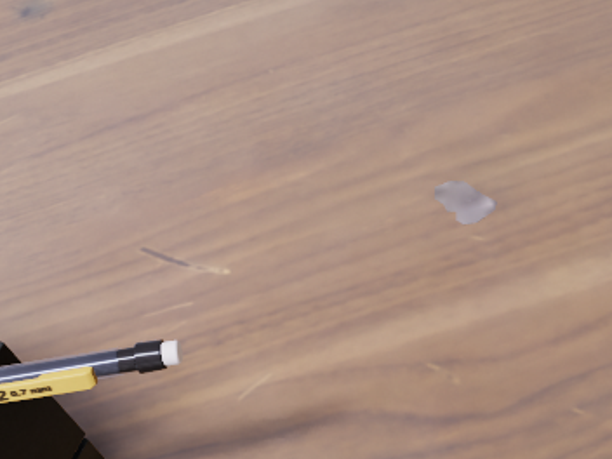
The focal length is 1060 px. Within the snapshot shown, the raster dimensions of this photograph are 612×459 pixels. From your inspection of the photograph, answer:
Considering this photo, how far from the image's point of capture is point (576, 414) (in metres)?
0.324

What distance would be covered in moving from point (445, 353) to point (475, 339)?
0.035ft

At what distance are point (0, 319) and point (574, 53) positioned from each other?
24.0 cm

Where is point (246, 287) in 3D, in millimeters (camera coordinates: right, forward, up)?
(-21, 377, -21)

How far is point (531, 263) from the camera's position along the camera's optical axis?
0.358 m

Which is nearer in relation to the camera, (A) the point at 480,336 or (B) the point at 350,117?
(A) the point at 480,336

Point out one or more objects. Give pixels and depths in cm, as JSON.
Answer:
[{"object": "writing utensil", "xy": [82, 367], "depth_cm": 26.6}]

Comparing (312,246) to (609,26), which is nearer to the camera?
(312,246)

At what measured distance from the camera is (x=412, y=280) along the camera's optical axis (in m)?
0.364

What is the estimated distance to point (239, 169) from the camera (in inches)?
16.13

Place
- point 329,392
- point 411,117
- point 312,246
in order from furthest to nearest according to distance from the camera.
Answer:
point 411,117 → point 312,246 → point 329,392

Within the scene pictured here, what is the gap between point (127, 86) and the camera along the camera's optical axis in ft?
1.475

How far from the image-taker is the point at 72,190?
42.1 cm

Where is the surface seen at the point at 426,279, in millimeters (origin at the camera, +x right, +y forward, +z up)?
(42, 363, -17)

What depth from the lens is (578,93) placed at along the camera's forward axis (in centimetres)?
39.7

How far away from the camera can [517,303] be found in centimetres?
35.1

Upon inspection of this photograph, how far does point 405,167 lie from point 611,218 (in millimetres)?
77

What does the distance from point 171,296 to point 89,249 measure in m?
0.043
